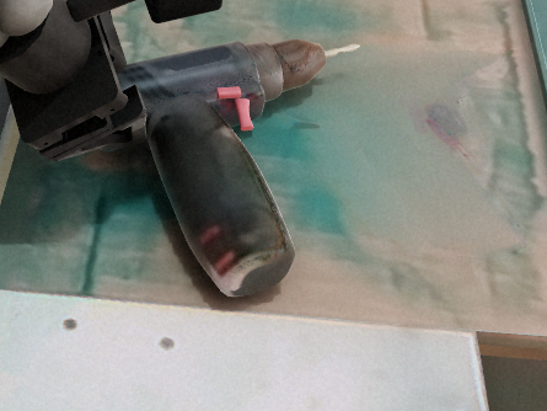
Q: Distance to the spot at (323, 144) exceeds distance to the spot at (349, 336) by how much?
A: about 4in
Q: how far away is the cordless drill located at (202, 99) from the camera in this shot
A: about 22in
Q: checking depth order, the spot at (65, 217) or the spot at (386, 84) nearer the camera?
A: the spot at (65, 217)
